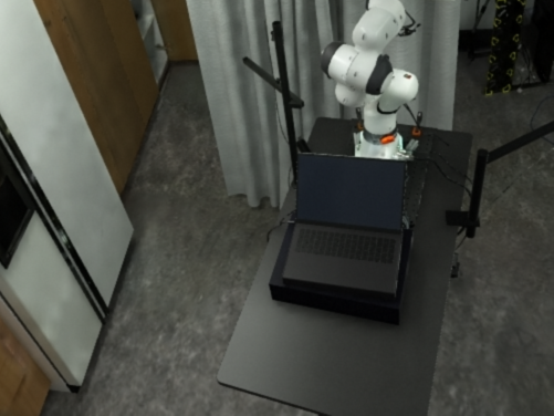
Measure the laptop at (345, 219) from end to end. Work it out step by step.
Actual size ≈ 42.3 cm
Opposite edges: (338, 291), (353, 156)
Size in pixels = √((353 - 338)² + (291 - 156)²) = 136 px
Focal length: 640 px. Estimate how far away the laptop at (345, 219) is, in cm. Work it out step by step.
Distance = focal length × actual size / size in pixels = 640 × 42.3 / 136 = 199.1 cm
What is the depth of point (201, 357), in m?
2.889
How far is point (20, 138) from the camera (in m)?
2.331
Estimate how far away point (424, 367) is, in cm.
183.9
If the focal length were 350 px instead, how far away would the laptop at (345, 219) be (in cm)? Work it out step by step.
Distance = focal length × actual size / size in pixels = 350 × 42.3 / 136 = 108.9 cm
